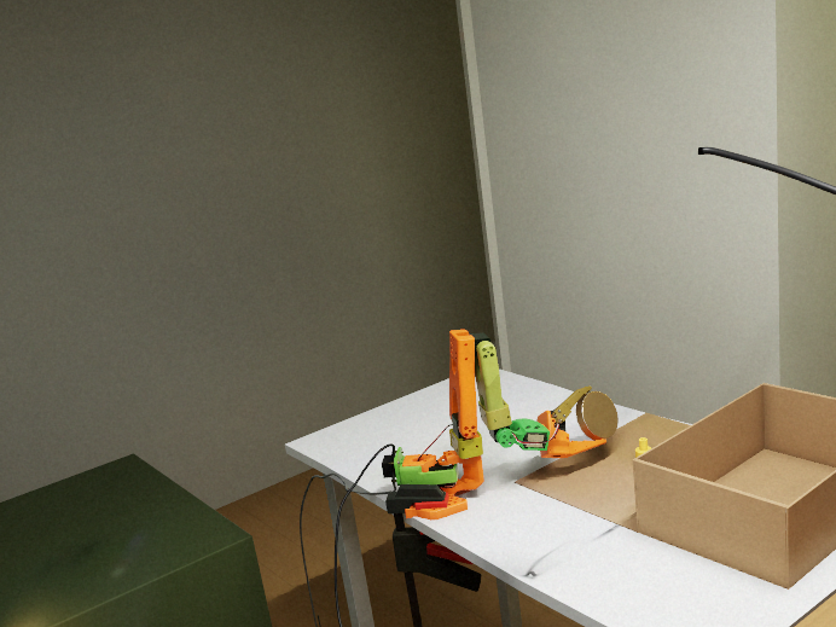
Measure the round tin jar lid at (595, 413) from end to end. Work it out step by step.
Actual size ≈ 7.1 cm
Endpoints: (591, 391), (601, 438)
Apparent size = √((601 - 591)² + (438 - 391)²) = 48 px
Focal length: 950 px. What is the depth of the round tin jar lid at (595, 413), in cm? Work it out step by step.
Distance from the camera = focal length · actual size / apparent size = 950 · 7.1 / 48 = 140.5 cm
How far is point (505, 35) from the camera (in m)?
2.122
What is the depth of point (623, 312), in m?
2.133
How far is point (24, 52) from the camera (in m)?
2.495
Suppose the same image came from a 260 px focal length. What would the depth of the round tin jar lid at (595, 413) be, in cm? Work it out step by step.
Distance from the camera = focal length · actual size / apparent size = 260 · 7.1 / 48 = 38.5 cm
